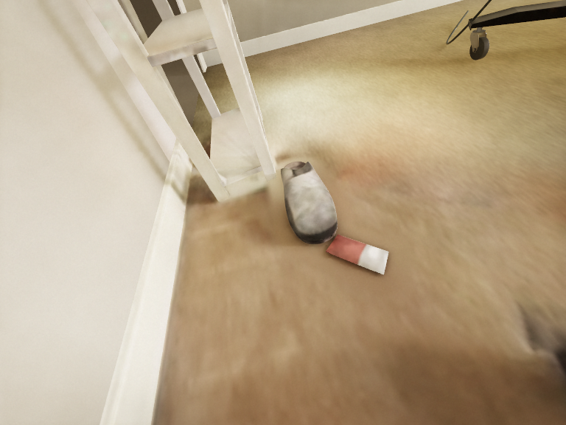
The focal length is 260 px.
distance from the red white rectangular block at [363, 257] to the grey slipper at [306, 218] is roughly 139 mm
The camera sees the red white rectangular block at [363, 257] at a depth of 496 mm.
Looking through the camera, the grey slipper at [306, 218] is about 549 mm away.
Along the camera's viewing axis, the surface at [293, 192] is 585 mm out.
Seen from the camera, the surface at [312, 196] lies at a depth of 569 mm.
Along the depth axis, the surface at [167, 4] lies beyond the surface at [319, 195] by 124 mm.
The camera is separated from the surface at [559, 7] by 835 mm.
